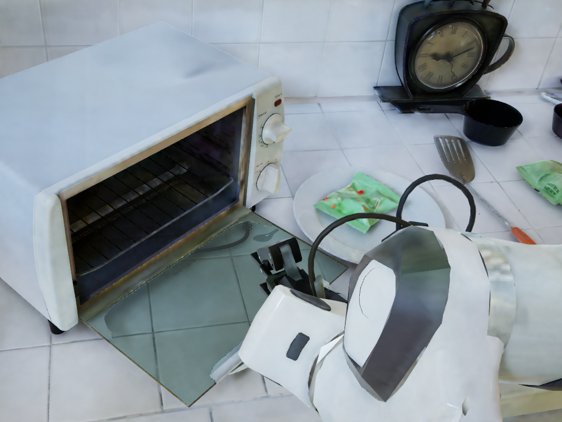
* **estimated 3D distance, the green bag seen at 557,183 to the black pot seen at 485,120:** 197 mm
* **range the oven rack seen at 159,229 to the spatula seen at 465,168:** 520 mm
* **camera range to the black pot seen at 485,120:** 1181 mm
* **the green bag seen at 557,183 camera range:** 1037 mm
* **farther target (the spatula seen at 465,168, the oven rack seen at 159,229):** The spatula
